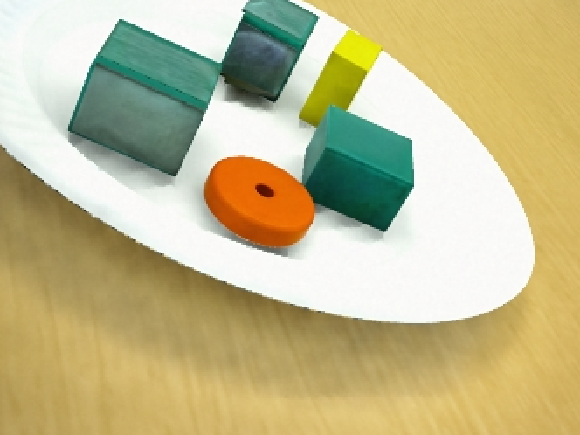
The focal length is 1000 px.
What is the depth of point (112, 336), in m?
0.266
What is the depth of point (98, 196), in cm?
27.5
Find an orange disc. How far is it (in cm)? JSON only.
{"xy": [247, 208], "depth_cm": 31.5}
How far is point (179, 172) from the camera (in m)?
0.334
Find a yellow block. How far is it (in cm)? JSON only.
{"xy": [355, 65], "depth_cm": 37.6}
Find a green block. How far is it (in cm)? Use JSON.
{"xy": [123, 109], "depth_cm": 31.6}
